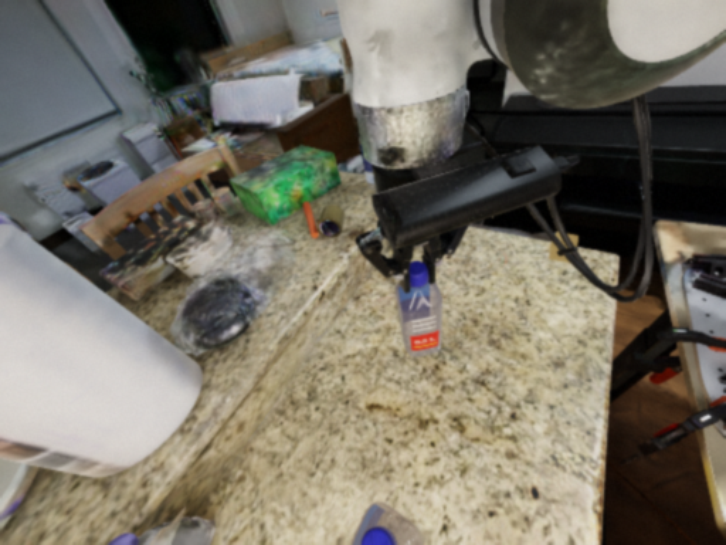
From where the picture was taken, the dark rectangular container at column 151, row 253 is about 61.7cm away.
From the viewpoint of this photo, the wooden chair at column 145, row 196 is 81.4cm away.
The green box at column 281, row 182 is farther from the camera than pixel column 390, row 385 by 16.7cm.
